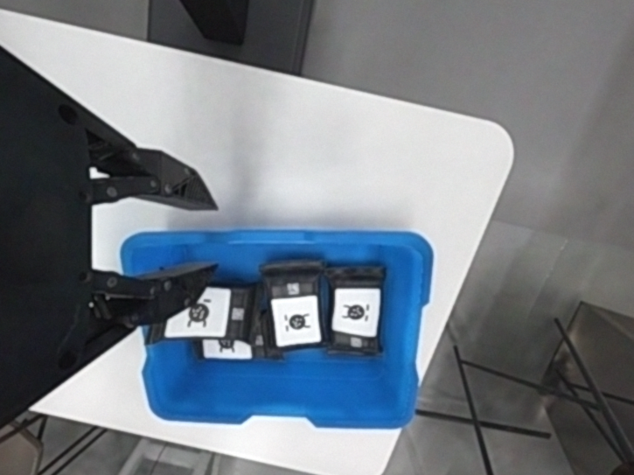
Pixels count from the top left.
Wrist camera up/down from the gripper axis toward the black packet located at [355, 310] - down
Wrist camera up/down from the gripper axis toward the point at [198, 366] - down
Wrist camera up/down from the gripper axis toward the point at [253, 215] - up
Wrist camera up/down from the gripper axis toward the point at [378, 315] - down
the black packet located at [355, 310] left/right from fingers - right 154 mm
the black packet located at [355, 310] ahead of fingertips along the approach axis - 86 mm
the point at [198, 366] left/right from fingers - left 71 mm
